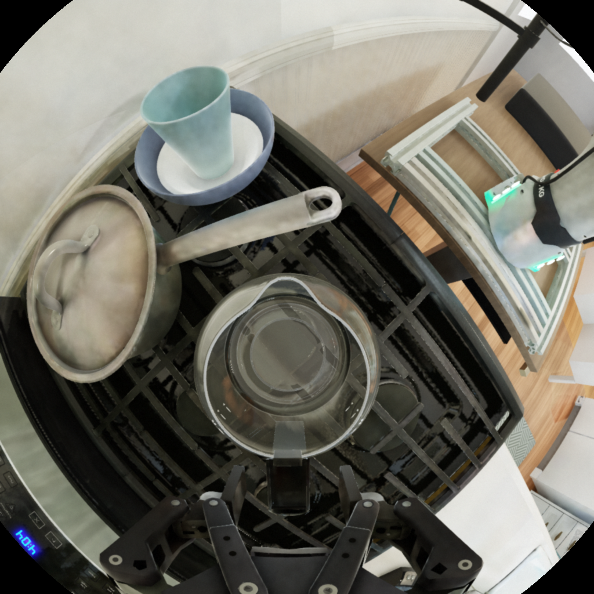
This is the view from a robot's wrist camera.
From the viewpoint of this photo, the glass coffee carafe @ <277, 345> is 275 mm away.
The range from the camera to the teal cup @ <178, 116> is 220 mm.
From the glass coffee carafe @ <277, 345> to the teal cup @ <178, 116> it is 288 mm.
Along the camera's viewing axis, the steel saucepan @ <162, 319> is 230 mm out.
